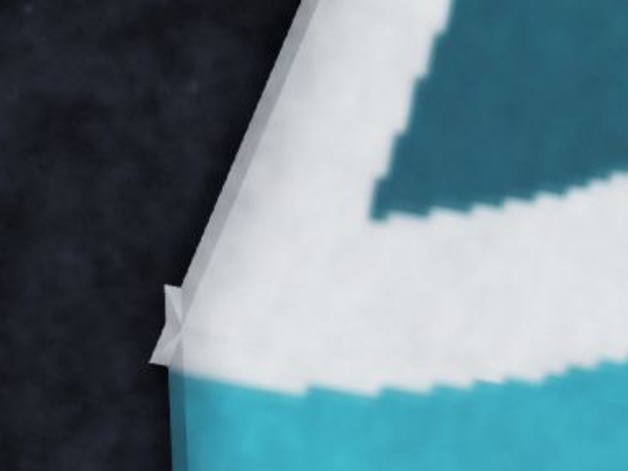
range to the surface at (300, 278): 108 mm.
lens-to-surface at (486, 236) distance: 110 mm.
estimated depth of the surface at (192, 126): 110 mm.
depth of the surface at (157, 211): 110 mm.
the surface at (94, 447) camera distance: 109 mm.
